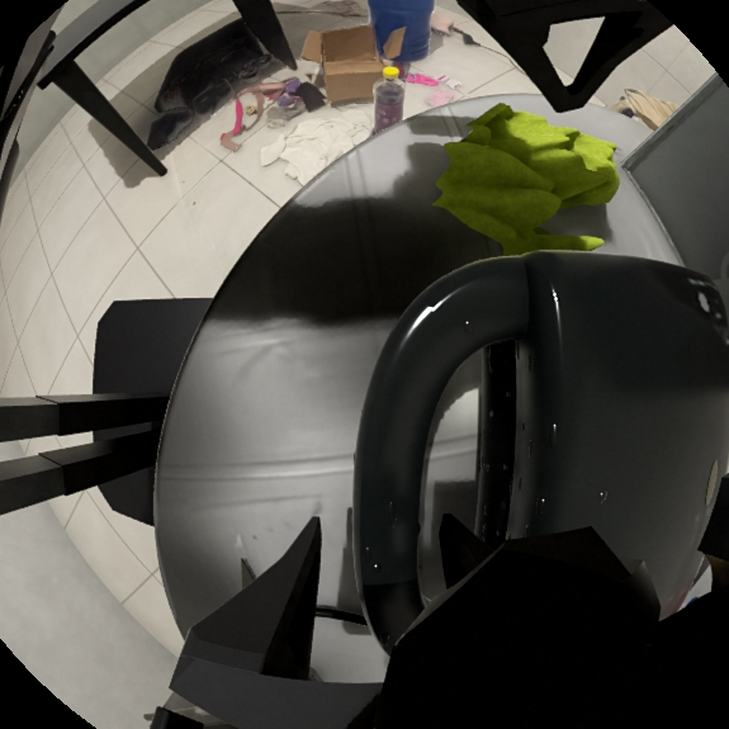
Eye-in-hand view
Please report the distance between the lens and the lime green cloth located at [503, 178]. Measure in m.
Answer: 0.142 m
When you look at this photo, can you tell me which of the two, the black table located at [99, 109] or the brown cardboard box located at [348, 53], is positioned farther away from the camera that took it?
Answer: the brown cardboard box
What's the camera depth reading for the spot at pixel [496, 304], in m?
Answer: 0.101 m
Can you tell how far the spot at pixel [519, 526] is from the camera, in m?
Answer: 0.098 m
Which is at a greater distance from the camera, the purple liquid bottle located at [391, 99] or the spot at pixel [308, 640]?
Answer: the purple liquid bottle located at [391, 99]
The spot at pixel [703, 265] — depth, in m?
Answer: 0.143 m
